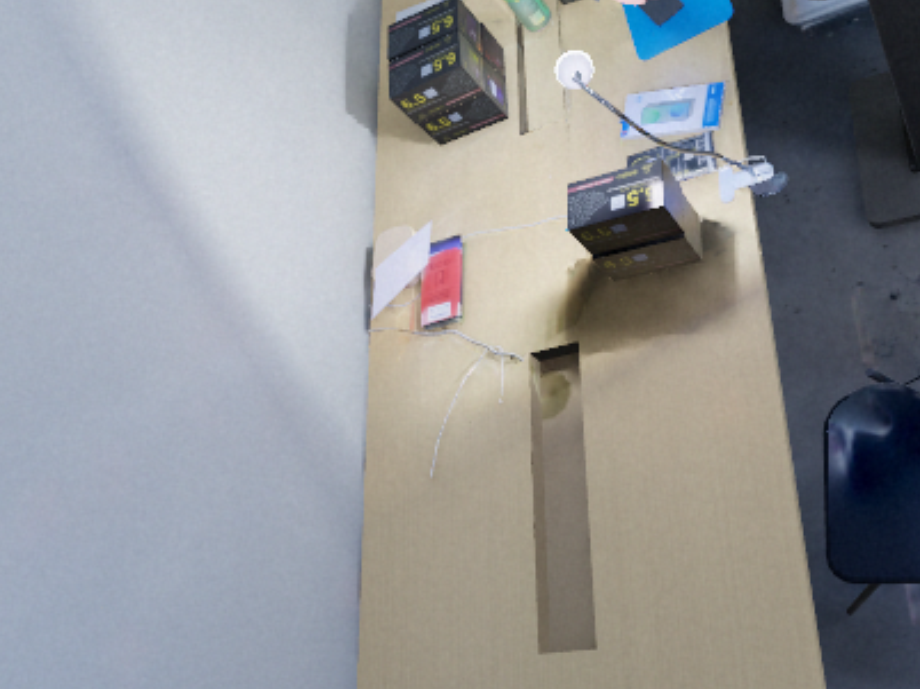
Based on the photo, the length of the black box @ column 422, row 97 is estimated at 0.2 meters.
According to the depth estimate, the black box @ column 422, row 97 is 2.0 meters from the camera.
